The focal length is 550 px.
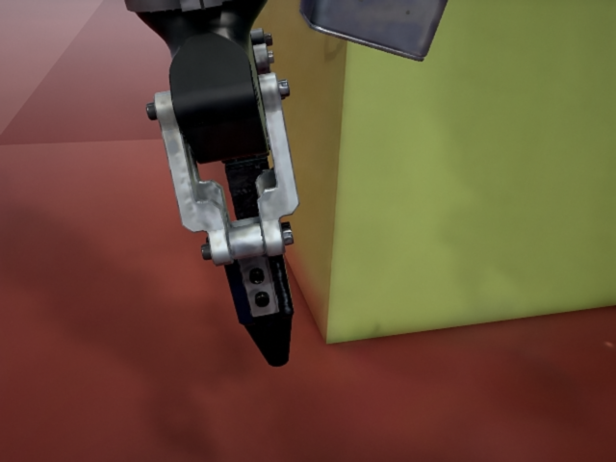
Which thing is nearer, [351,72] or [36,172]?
[351,72]

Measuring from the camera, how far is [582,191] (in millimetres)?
548

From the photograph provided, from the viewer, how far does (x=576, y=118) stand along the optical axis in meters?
0.507

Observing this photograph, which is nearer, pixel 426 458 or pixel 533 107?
pixel 426 458

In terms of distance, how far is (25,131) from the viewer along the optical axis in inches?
44.40

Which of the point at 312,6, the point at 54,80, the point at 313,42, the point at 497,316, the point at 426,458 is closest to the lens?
the point at 312,6

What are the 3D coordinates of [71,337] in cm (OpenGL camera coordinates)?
(-23.6, -10.6, -54.8)

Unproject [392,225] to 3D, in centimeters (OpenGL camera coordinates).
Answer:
(7.8, 0.5, -50.9)

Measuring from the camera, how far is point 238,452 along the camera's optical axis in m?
0.431

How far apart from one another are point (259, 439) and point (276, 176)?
1.095 feet

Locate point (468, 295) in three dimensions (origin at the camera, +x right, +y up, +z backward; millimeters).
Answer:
(167, -67, -573)

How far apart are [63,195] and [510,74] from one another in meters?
0.676

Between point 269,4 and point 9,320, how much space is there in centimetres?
47.0

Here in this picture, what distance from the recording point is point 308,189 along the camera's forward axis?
570mm

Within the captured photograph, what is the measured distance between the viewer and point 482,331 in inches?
22.99

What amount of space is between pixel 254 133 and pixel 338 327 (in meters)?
0.401

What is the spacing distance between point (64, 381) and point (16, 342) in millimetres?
85

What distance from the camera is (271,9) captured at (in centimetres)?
66.8

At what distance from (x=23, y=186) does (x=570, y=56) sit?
2.610 feet

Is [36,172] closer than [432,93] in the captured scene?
No

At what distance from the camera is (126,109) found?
1.310 metres

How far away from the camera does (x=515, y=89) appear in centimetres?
47.7

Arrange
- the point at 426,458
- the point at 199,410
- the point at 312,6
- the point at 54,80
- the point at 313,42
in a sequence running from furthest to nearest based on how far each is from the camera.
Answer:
1. the point at 54,80
2. the point at 313,42
3. the point at 199,410
4. the point at 426,458
5. the point at 312,6
